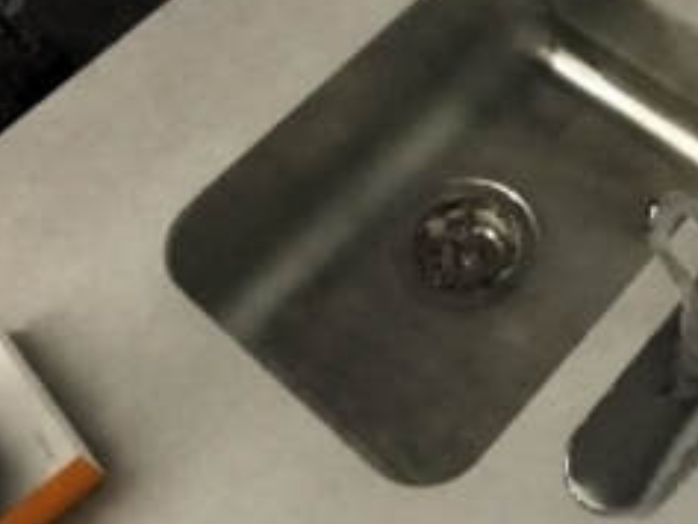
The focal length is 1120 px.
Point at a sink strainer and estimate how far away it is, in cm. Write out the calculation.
Pixel: (455, 234)
Edge pixels: (434, 282), (501, 215)
Apparent size = sqrt((501 - 434)**2 + (282 - 215)**2) = 95 px
Real size ~ 7.8 cm
Distance = focal length * real size / apparent size = 1120 * 7.8 / 95 = 92.0 cm
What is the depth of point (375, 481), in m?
0.65
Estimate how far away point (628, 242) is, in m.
0.89
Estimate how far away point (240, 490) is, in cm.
65.3
